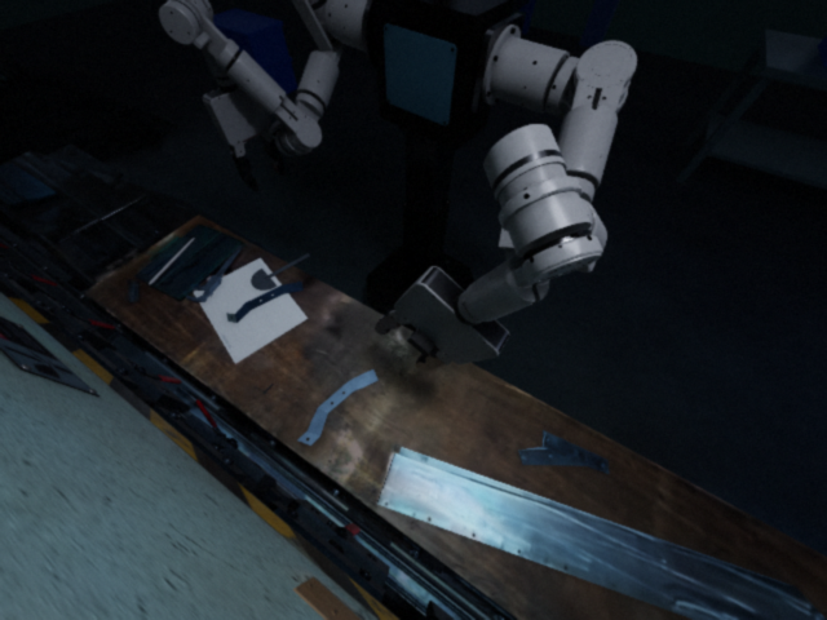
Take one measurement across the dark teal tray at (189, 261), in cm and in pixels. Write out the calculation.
True size ≈ 26.4 cm
Opposite edges: (156, 289), (223, 233)
Apparent size = √((223 − 156)² + (289 − 233)²) = 87 px
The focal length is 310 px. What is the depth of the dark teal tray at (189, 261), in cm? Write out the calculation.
Depth = focal length × true size ÷ apparent size = 310 × 26.4 ÷ 87 = 94.1 cm
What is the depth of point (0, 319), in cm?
30.1
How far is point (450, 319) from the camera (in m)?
0.43
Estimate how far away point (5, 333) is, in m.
0.28
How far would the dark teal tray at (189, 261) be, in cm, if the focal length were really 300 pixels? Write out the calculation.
Depth = focal length × true size ÷ apparent size = 300 × 26.4 ÷ 87 = 91.0 cm
